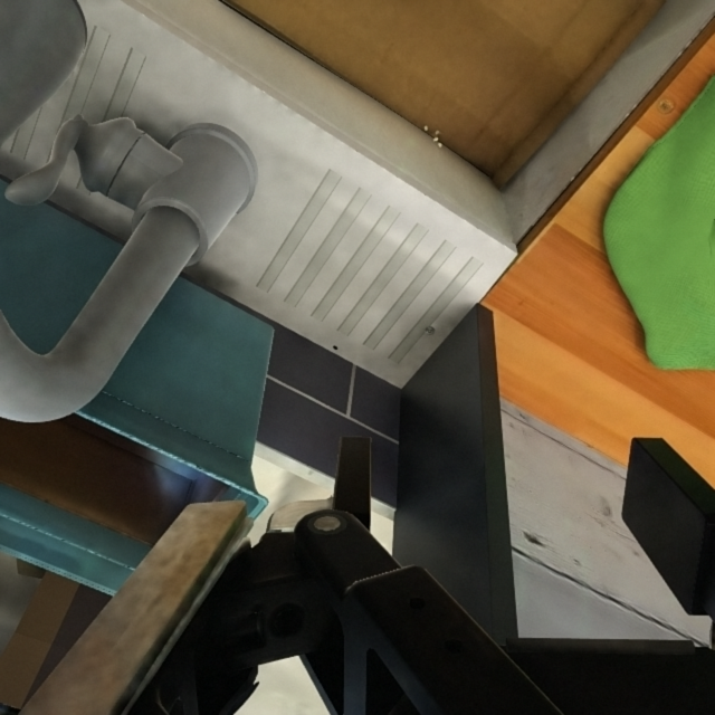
Should the end effector go left or right so it's aligned with the faucet handle?
A: left
B: right
A
whats the distance to the grey faucet at <134, 285> from the gripper fingers
A: 105 mm
B: 152 mm
C: 219 mm
D: 73 mm
B
Tell me the horizontal and vertical moves to align the end effector with the point at <10, 522>.
A: left by 185 mm; down by 84 mm
B: right by 185 mm; up by 84 mm
C: right by 185 mm; down by 84 mm
D: left by 185 mm; up by 84 mm
A
Suppose you drive the end effector forward by 300 mm. Would you still come up short of the faucet handle?
A: No
B: Yes
A
